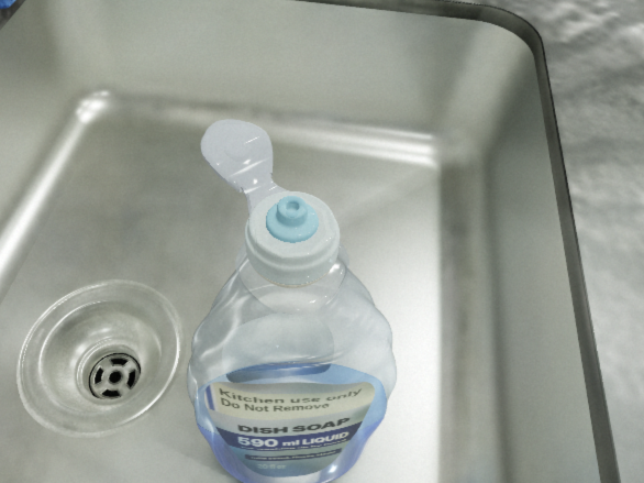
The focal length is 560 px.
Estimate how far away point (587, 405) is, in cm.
25.2
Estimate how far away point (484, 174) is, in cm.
47.1
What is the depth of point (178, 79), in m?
0.535
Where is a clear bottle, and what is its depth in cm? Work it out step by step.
Pixel: (320, 403)
Edge pixels: (189, 362), (395, 362)
Apparent size = 395 - 189 = 206 px
Actual size ≈ 9.4 cm
Depth = focal length * actual size / apparent size = 560 * 9.4 / 206 = 25.6 cm
